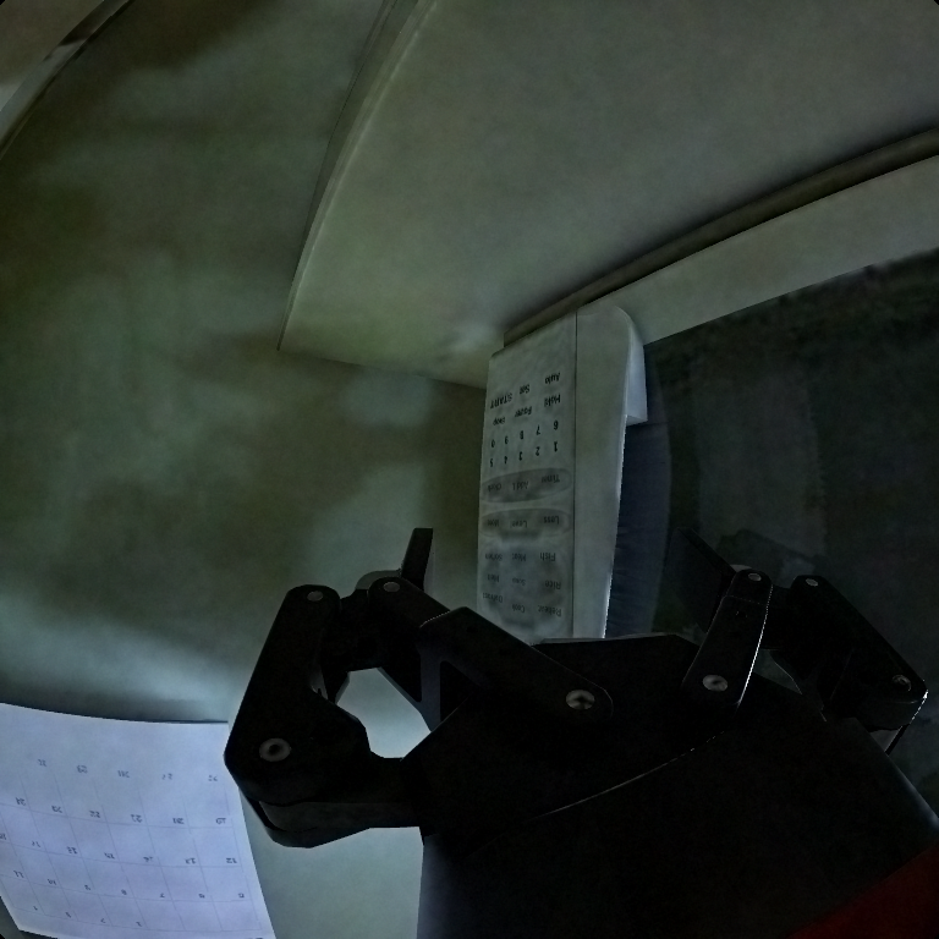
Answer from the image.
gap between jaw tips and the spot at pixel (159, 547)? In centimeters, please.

31.0

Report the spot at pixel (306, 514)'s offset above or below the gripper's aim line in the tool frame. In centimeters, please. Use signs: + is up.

-6.8

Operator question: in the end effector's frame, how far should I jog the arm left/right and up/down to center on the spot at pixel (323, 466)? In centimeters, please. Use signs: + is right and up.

[-15.6, -3.3]

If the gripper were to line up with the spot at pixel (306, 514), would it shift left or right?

left

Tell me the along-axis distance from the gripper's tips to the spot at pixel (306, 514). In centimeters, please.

18.7

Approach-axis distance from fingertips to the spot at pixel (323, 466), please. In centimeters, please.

21.1

